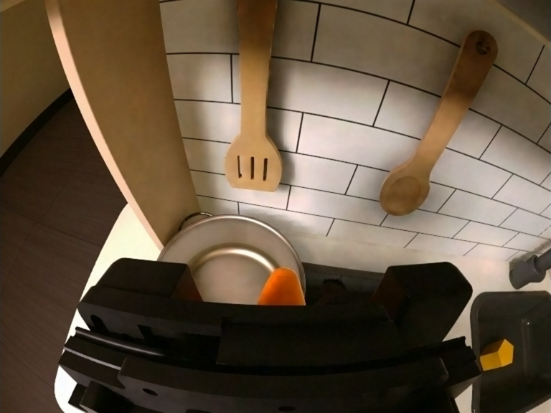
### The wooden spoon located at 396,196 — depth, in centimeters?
Approx. 17.9 centimeters

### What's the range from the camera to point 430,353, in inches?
Approx. 1.4 inches

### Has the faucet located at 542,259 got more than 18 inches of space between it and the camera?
No

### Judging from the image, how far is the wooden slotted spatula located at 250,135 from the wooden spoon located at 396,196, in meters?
Approx. 0.118 meters

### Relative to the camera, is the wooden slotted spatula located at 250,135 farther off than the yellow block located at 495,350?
No

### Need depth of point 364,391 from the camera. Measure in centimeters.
Approx. 2.5 centimeters

